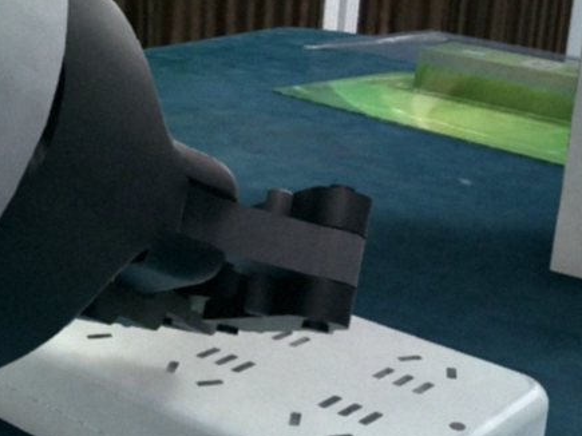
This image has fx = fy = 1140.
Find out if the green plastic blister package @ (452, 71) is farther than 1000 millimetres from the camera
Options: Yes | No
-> No
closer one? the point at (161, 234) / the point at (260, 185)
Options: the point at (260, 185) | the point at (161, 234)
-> the point at (161, 234)
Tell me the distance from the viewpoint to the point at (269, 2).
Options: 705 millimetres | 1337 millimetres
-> 1337 millimetres
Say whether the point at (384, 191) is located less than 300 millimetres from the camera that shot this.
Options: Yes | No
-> No
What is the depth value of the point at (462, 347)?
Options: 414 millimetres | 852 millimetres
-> 414 millimetres
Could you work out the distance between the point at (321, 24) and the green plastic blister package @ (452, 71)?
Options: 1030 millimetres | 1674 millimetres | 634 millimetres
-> 634 millimetres
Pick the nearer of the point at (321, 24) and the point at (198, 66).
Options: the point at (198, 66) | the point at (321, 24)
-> the point at (198, 66)
